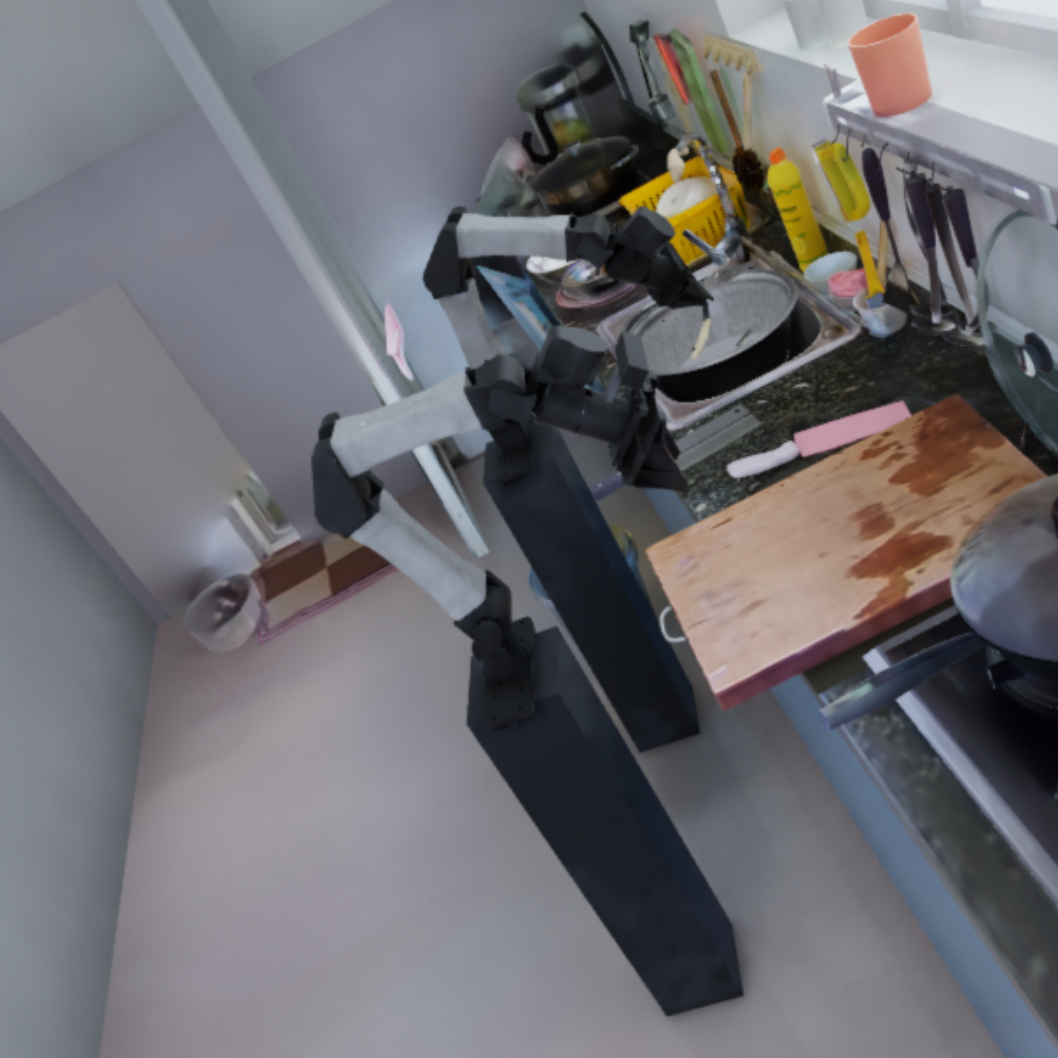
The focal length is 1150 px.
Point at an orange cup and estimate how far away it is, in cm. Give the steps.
Location: (903, 86)
Edge pixels: (860, 77), (924, 55)
Apparent size = sqrt((924 - 860)^2 + (77 - 55)^2) = 68 px
Real size: about 8.6 cm
Distance = focal length * real size / apparent size = 1150 * 8.6 / 68 = 145.4 cm
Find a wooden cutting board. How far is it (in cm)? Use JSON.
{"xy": [759, 560], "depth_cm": 155.3}
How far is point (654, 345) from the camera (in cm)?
231.5
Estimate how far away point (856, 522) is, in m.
1.53
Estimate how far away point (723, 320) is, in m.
2.34
